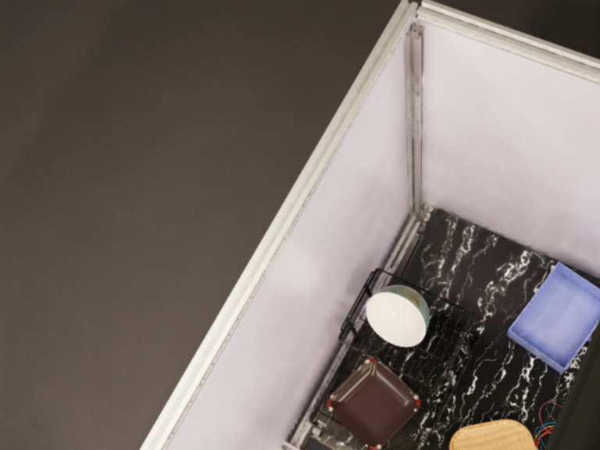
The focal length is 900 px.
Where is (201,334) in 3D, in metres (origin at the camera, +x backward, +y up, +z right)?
(-3.232, -0.393, -0.353)

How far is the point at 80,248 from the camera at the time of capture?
3404 mm

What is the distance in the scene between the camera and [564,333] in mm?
2314

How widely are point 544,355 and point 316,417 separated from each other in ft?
1.975

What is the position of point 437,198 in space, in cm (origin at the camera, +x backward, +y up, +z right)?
(-244.5, 7.1, 37.1)

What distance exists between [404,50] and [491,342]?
93.8 cm

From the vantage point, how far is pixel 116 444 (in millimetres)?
3140

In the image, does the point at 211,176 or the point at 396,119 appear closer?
the point at 396,119

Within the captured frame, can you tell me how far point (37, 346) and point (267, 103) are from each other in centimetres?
125.5

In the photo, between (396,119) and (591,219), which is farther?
(591,219)

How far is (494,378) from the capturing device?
2.304 meters

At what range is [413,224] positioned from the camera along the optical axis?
2.501 meters

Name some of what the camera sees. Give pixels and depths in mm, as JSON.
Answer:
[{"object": "dark brown tray", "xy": [358, 409], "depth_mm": 2302}, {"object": "black rack", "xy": [327, 389], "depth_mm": 2309}, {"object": "lavender open box", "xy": [558, 325], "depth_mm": 2323}]

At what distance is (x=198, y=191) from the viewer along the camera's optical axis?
11.217 ft

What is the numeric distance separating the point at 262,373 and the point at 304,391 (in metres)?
0.494

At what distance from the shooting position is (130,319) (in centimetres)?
328.5

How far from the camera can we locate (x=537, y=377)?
2.291m
